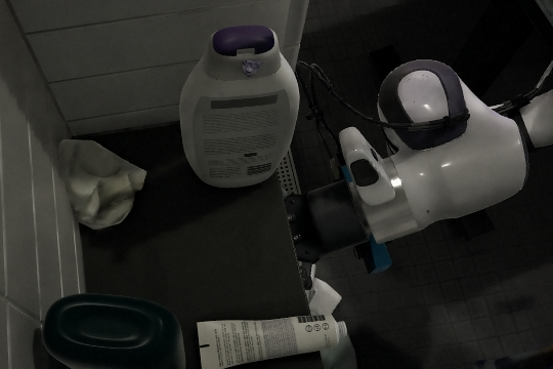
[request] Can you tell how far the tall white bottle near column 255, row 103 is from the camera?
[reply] 51.2 centimeters
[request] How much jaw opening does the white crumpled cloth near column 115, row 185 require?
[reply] 8.3 centimeters
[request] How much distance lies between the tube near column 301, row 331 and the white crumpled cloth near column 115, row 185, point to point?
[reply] 22.9 centimeters
